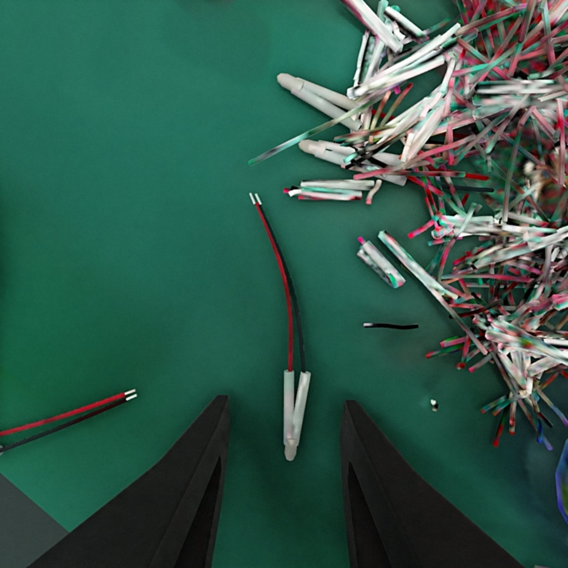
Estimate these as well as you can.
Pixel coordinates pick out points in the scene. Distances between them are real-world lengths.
How far apart, point to point, are point (94, 406) and point (487, 60)?
The distance from point (94, 406) to point (487, 60) is 0.131 m.
Estimate how far from the lens point (495, 106) is.
The camera depth at point (495, 106) is 0.093 m.
Check whether the distance from the camera to point (518, 102) is below 0.2 m. Yes or no?
yes
How far away does point (94, 406) sit from the point where this was shot?
The distance from the camera to point (94, 406) is 0.114 m.
What is the distance between the camera and point (407, 173)?
As far as I can tell, point (407, 173) is 0.100 m from the camera.
Estimate the real-world distance between point (518, 102) and point (537, 294).
Measured in 3D, the distance from point (518, 102) to point (537, 294) is 0.045 m.
In this image, is point (487, 60) over 0.05 m away from the camera? Yes or no?
yes
How far is point (537, 294) from me, looking through this camera?
The estimated depth of point (537, 294) from the camera is 0.101 m.
